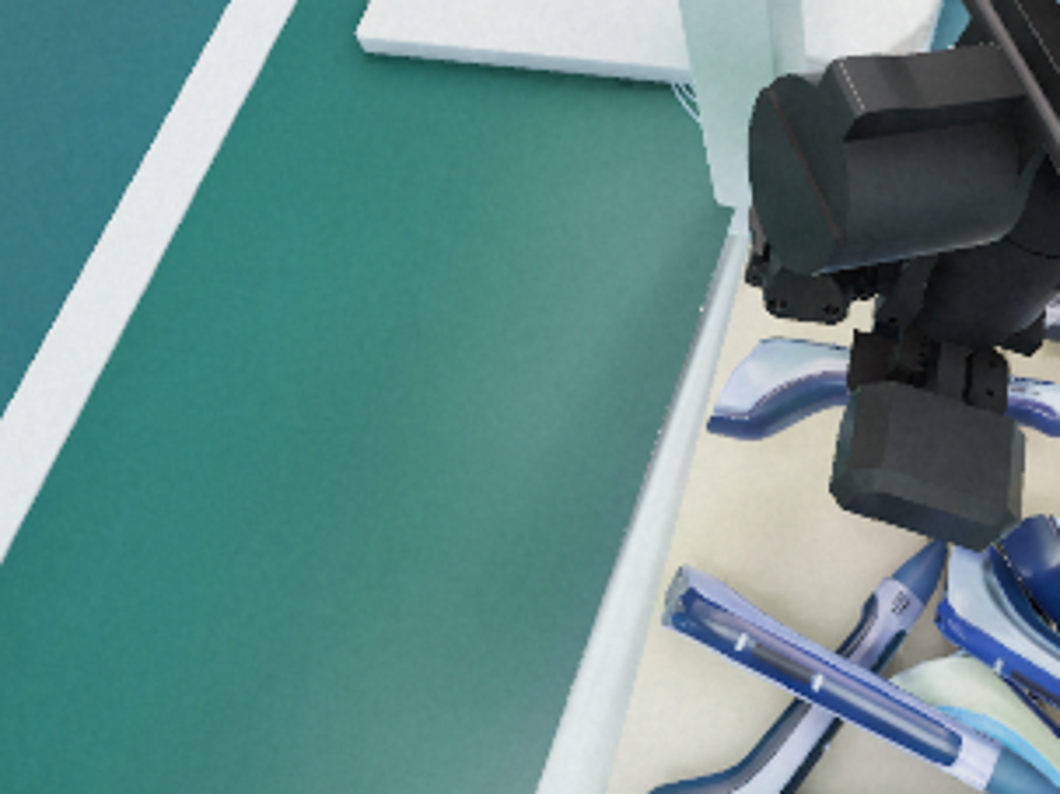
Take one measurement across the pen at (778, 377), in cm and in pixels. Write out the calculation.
Physical size ≈ 4.1 cm
Edge pixels: (778, 336), (778, 433)
Size in pixels = 433 - 336 = 97 px
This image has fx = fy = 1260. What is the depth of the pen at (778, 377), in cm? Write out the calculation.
Depth = focal length · physical size / size in pixels = 1260 · 4.1 / 97 = 53.3 cm
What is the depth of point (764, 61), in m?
0.531
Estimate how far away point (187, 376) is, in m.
0.674
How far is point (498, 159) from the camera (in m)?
0.702
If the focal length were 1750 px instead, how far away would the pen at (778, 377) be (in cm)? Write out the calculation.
Depth = focal length · physical size / size in pixels = 1750 · 4.1 / 97 = 74.0 cm
